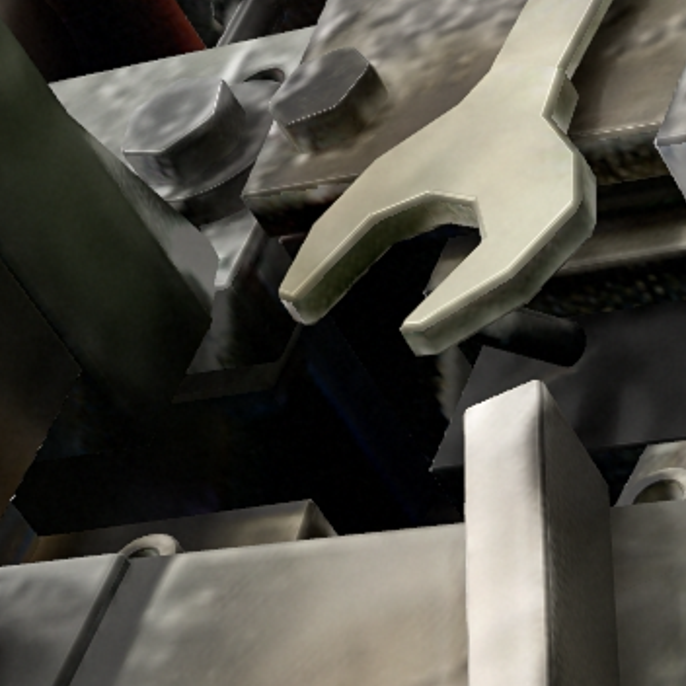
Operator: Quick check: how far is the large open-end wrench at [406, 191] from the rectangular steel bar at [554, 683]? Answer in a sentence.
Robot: A string stretched from the large open-end wrench at [406, 191] to the rectangular steel bar at [554, 683] would measure 20.4 cm.
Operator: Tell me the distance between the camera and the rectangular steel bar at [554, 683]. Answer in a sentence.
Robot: The rectangular steel bar at [554, 683] appears at a camera distance of 35.8 cm.
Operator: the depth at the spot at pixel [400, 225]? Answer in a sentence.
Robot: The spot at pixel [400, 225] appears at a camera distance of 55.2 cm.
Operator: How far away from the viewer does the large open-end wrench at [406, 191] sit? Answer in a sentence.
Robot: The large open-end wrench at [406, 191] appears at a camera distance of 55.1 cm.
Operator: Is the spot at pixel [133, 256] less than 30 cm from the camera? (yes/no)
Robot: No.
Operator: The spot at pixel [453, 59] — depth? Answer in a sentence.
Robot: Relative to the camera, the spot at pixel [453, 59] sits at a depth of 59.7 cm.
